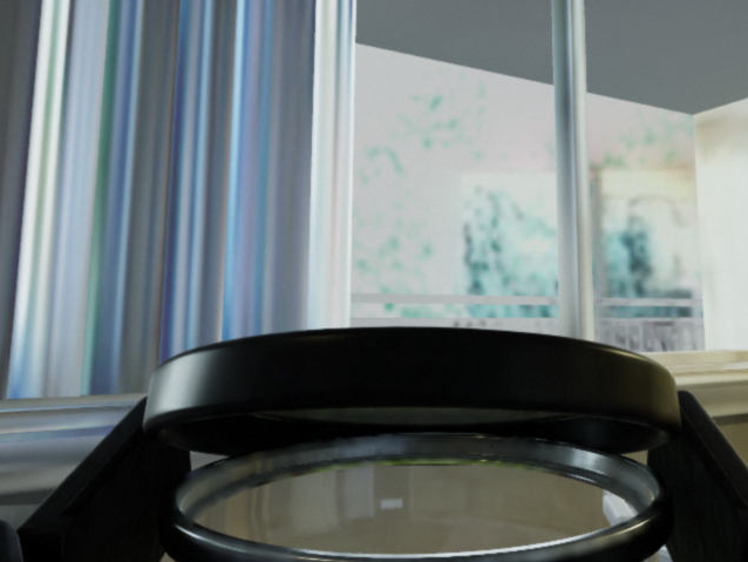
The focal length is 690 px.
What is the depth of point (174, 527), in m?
0.085
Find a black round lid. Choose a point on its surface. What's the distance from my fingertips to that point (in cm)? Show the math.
Where the fingertips would meet: at (421, 414), depth ~ 12.8 cm
Black round lid: at (456, 366), depth ~ 7.6 cm
Forward = object depth - fingertip depth = 7.6 - 12.8 = -5.2 cm
Right of the fingertips ~ 0.6 cm
Down from the fingertips ~ -2.0 cm
Distance = sqrt(forward**2 + right**2 + down**2) = sqrt((-5.2)**2 + 0.6**2 + (-2.0)**2) = 5.6 cm
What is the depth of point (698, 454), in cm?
9.4
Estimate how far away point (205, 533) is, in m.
0.081
